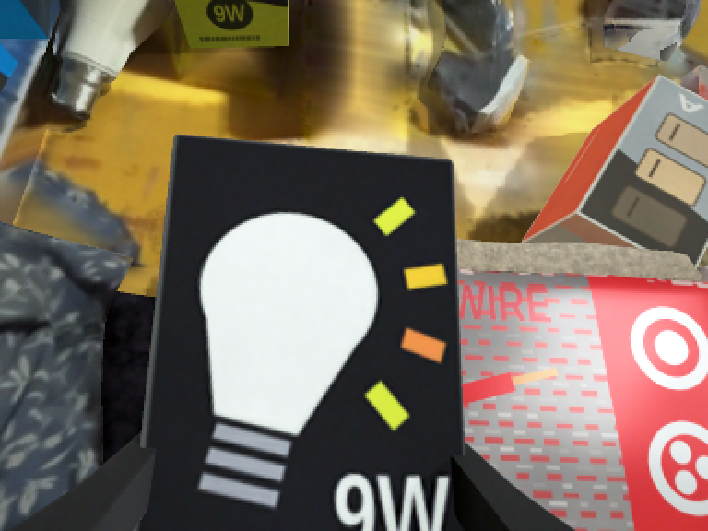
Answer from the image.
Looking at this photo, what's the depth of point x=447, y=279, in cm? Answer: 9.1
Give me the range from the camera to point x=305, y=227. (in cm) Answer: 9.0
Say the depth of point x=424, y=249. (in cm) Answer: 9.2
